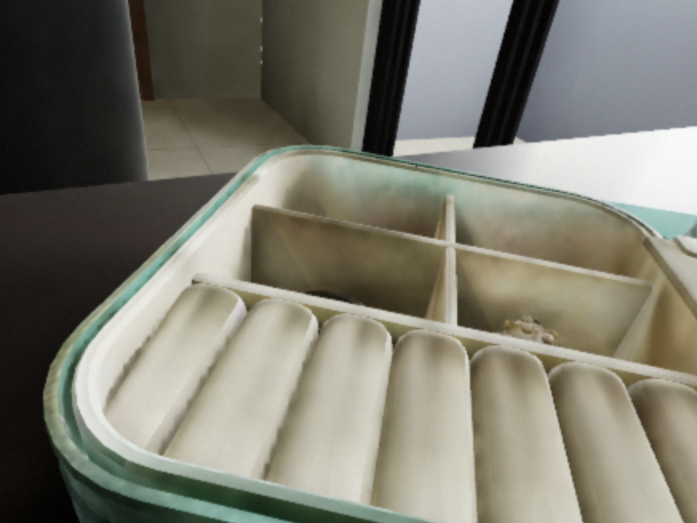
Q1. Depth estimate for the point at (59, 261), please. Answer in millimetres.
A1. Roughly 118 millimeters.

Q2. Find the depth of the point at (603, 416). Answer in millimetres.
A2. Roughly 60 millimeters.

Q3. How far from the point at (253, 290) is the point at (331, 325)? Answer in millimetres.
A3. Best guess: 14 millimeters.

